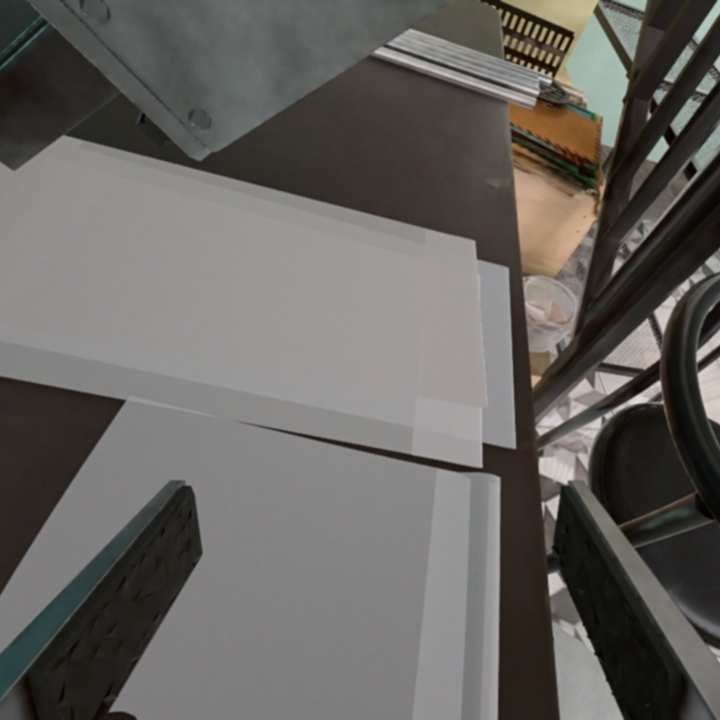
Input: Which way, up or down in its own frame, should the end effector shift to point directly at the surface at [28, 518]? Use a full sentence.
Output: To aim directly at the surface at [28, 518], the end effector must shift, in its own frame, down.
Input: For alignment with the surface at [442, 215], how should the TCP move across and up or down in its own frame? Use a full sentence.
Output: Aligning the claw with the surface at [442, 215] in the gripper's frame takes 0.035 meters to the right and 0.077 meters up.
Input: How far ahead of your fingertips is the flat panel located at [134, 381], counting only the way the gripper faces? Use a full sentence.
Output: In the pointing direction, the distance still to close between the jaws and the flat panel located at [134, 381] is 0.092 meters.
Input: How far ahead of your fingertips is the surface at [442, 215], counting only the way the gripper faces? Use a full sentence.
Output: In the pointing direction, the distance still to close between the jaws and the surface at [442, 215] is 0.254 meters.
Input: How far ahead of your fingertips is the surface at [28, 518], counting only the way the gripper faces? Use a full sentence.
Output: In the pointing direction, the distance still to close between the jaws and the surface at [28, 518] is 0.043 meters.
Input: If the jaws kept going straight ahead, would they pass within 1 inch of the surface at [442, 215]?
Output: no
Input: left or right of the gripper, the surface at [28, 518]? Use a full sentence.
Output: In this image, the surface at [28, 518] sits on the gripper's left.
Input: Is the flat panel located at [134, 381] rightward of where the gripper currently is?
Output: no
